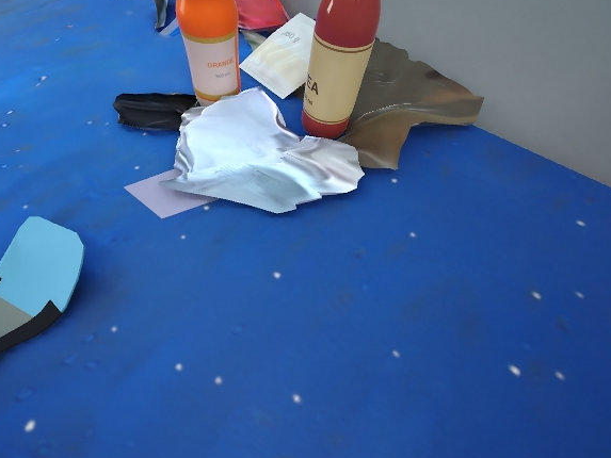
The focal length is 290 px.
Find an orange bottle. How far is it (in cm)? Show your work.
Position in the image: (211, 27)
Edge pixels: (182, 37), (237, 34)
Apparent size = √((237 - 182)² + (37 - 34)²) = 55 px
Actual size ≈ 6.3 cm
Depth = focal length × actual size / apparent size = 290 × 6.3 / 55 = 33.2 cm
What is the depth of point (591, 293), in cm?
31.2
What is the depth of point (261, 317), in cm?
28.3
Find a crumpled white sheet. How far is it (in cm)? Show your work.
Position in the image: (263, 149)
Edge pixels: (128, 190), (313, 137)
Apparent size = √((313 - 128)² + (190 - 137)²) = 192 px
Actual size ≈ 23.9 cm
Depth = focal length × actual size / apparent size = 290 × 23.9 / 192 = 36.1 cm
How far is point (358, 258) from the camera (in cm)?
32.1
